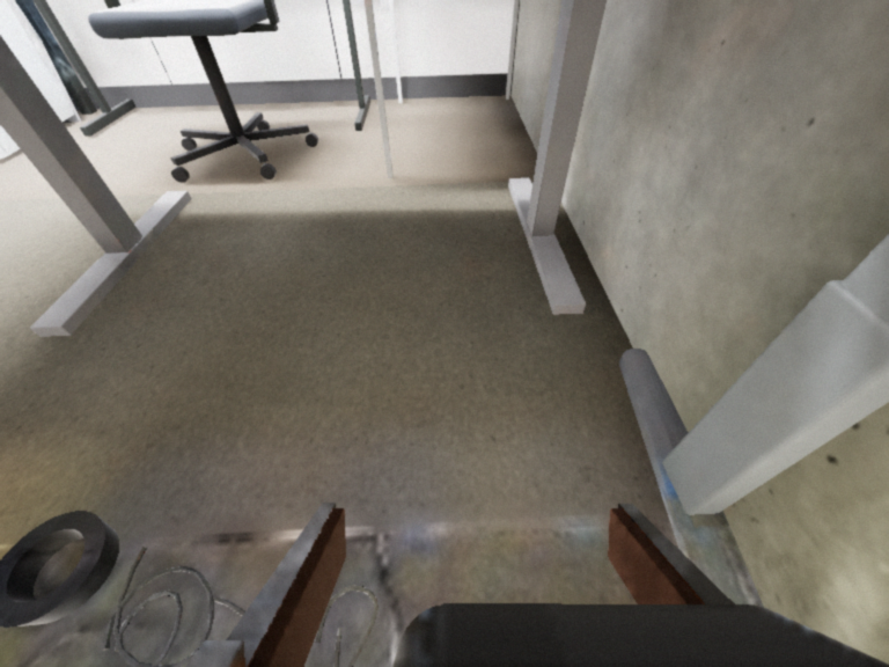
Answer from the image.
According to the wrist camera, the spot at (880, 364) sits relative to the claw's center line at 1.7 cm up.
The distance separating the spot at (862, 328) from the fingertips is 37.7 cm.
From the lens, the spot at (854, 385) is about 29.9 cm away.
The spot at (880, 364) sits 28.1 cm from the camera.
